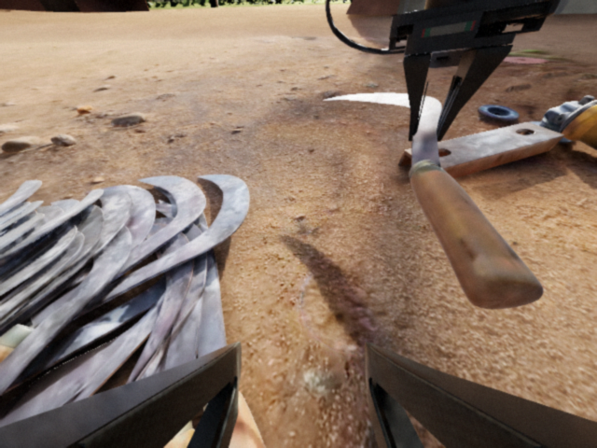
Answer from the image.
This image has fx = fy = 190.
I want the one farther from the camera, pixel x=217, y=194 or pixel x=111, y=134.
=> Pixel x=111, y=134.
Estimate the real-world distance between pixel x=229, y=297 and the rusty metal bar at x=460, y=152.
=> 0.469 meters.
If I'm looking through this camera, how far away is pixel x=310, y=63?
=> 0.971 meters.
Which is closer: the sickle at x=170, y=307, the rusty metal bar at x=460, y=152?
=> The sickle.
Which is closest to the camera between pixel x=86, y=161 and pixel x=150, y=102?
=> Pixel x=86, y=161.
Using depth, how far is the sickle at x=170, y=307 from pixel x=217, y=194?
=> 0.209 meters.
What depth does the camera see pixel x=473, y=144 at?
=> 0.381 meters.
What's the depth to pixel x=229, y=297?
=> 0.224 meters.
